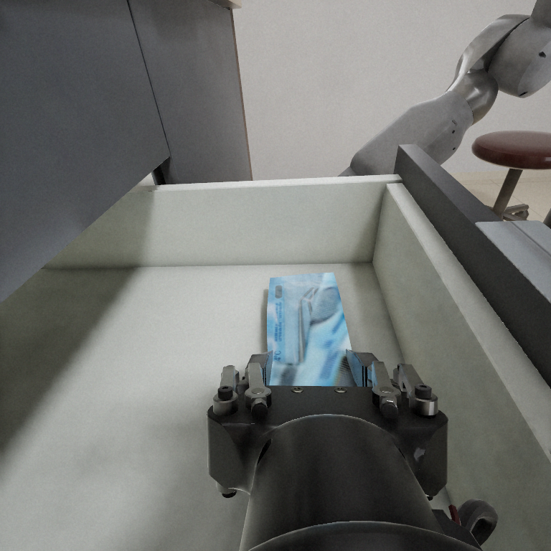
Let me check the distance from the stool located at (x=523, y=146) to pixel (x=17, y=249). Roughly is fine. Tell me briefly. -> As the crow flies, the stool located at (x=523, y=146) to pixel (x=17, y=249) is 155 centimeters.
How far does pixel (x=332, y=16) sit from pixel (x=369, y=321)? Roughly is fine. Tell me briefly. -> The distance separating pixel (x=369, y=321) and pixel (x=332, y=16) is roughly 194 centimeters.
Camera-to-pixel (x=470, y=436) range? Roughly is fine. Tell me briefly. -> Pixel (x=470, y=436) appears at a camera distance of 15 centimeters.
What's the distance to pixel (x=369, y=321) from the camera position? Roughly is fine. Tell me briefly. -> Along the camera's viewing axis, pixel (x=369, y=321) is 29 centimeters out.
